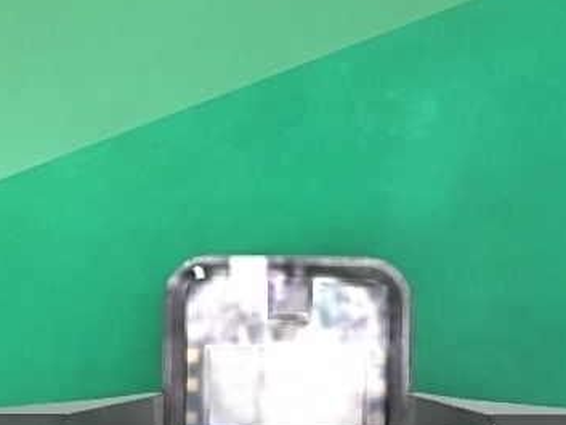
Question: Which one's nearer, the spot at pixel column 526, row 419 or the spot at pixel column 263, row 268? Tell me briefly.
Answer: Should be the spot at pixel column 526, row 419.

Question: Estimate how far from the lens the spot at pixel column 244, row 355 is. (Unit: cm) Tell me briefly.
Answer: 20.9 cm.

Question: If you measured from the camera, would the spot at pixel column 319, row 23 or the spot at pixel column 295, row 323 be closer? Tell me briefly.
Answer: The spot at pixel column 295, row 323 is nearer.

Question: The spot at pixel column 72, row 56: more than 20 cm from the lens or not?
Answer: Yes

Question: Find the depth of the spot at pixel column 266, row 63. (Unit: cm) Tell me briefly.
Answer: Roughly 26.7 cm from the viewpoint.

Question: Estimate the distance that separates the spot at pixel column 263, row 268 and the spot at pixel column 319, row 23. (Unit: cm) Tell me briefly.
Answer: Around 8.1 cm.

